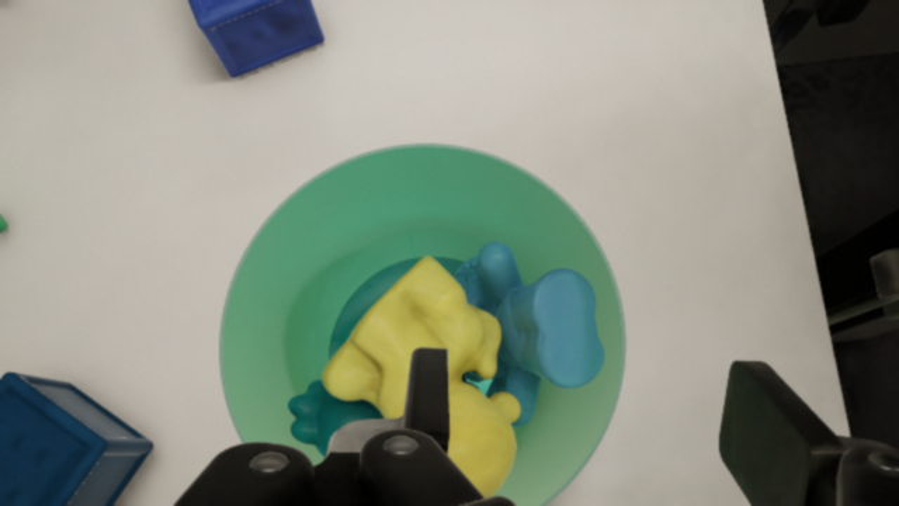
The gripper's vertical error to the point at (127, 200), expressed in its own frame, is 1.6 centimeters down.
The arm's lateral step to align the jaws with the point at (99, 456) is 16.6 centimeters to the left.
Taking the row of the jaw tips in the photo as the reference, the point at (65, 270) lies above it.
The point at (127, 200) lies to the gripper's left.
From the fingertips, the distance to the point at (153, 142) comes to 31.6 centimeters.
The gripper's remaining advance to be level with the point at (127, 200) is 24.8 centimeters.
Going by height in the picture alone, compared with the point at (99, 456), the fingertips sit higher.
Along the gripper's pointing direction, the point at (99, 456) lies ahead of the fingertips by 13.7 centimeters.
